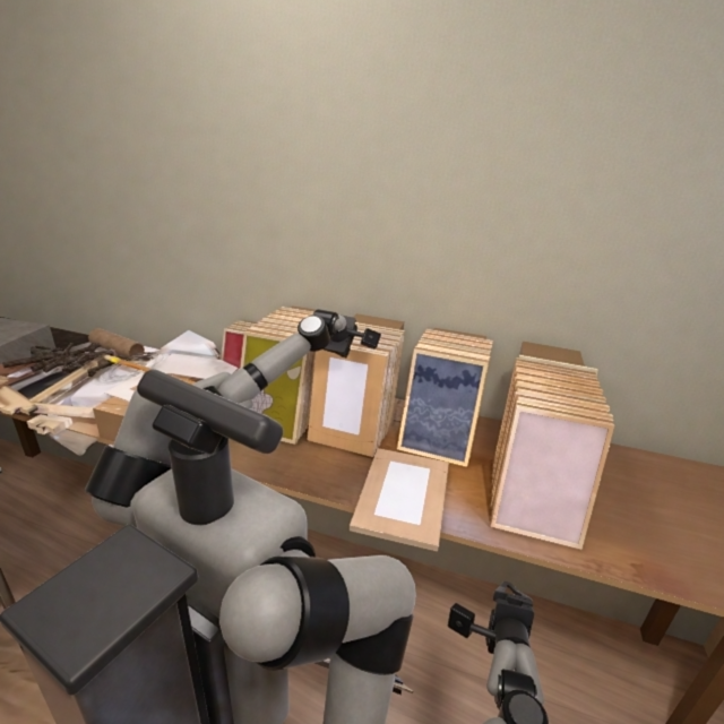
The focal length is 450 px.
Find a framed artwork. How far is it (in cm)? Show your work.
Position in the image: (390, 508)
Endpoints: (362, 490), (443, 506)
Span in pixels = sqrt((443 - 362)^2 + (506 - 490)^2) = 83 px
Real span ≈ 20.7 cm
Depth = focal length * real span / span in pixels = 450 * 20.7 / 83 = 112.2 cm
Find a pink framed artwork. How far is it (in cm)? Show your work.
Position in the image: (558, 453)
Endpoints: (534, 537), (565, 414)
Span in pixels = sqrt((565 - 534)^2 + (537 - 414)^2) = 127 px
Real span ≈ 30.8 cm
Depth = focal length * real span / span in pixels = 450 * 30.8 / 127 = 109.1 cm
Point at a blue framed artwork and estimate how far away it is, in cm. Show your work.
Position in the image: (432, 428)
Endpoints: (405, 400), (477, 414)
Span in pixels = sqrt((477 - 405)^2 + (414 - 400)^2) = 73 px
Real span ≈ 20.7 cm
Depth = focal length * real span / span in pixels = 450 * 20.7 / 73 = 127.6 cm
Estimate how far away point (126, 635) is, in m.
0.385
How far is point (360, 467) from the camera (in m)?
1.268
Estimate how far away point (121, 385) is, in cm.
139.2
